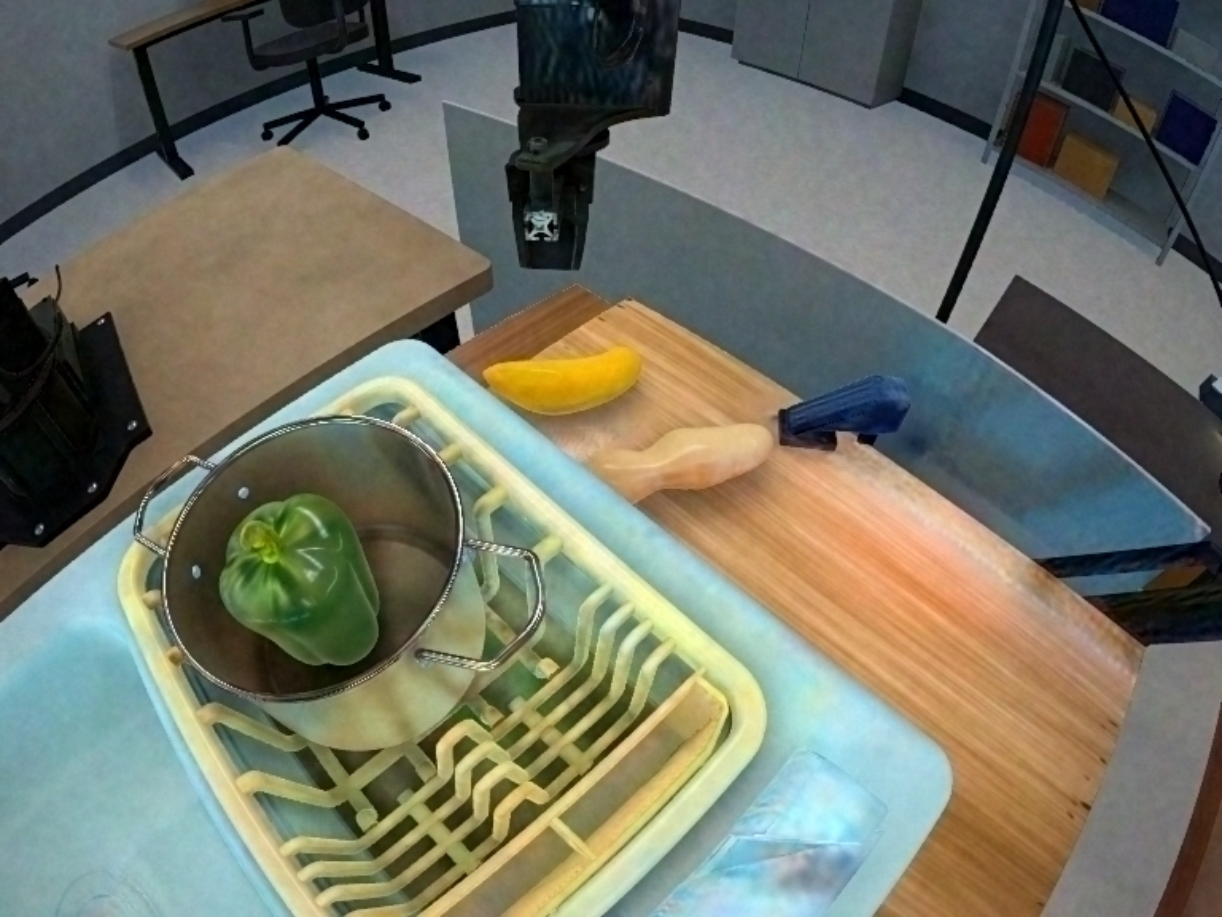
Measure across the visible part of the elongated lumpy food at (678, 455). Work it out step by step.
Actual size ~ 2.8 cm
Opposite edges: (673, 430), (686, 488)
Size in pixels = sqrt((686 - 673)**2 + (488 - 430)**2) = 59 px
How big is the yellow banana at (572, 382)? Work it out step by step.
Actual size ~ 7.6 cm
Opposite edges: (498, 393), (639, 374)
Size in pixels = sqrt((639 - 498)**2 + (393 - 374)**2) = 142 px
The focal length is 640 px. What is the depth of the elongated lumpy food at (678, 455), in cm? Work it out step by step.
Distance = focal length * actual size / size in pixels = 640 * 2.8 / 59 = 30.4 cm
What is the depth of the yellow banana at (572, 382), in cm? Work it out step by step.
Distance = focal length * actual size / size in pixels = 640 * 7.6 / 142 = 34.3 cm
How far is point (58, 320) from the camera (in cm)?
28.7
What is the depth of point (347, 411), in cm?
21.6
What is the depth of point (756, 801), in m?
0.143
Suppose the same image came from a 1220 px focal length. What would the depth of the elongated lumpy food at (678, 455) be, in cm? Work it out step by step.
Distance = focal length * actual size / size in pixels = 1220 * 2.8 / 59 = 57.9 cm
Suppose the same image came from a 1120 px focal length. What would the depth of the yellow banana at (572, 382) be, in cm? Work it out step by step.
Distance = focal length * actual size / size in pixels = 1120 * 7.6 / 142 = 59.9 cm
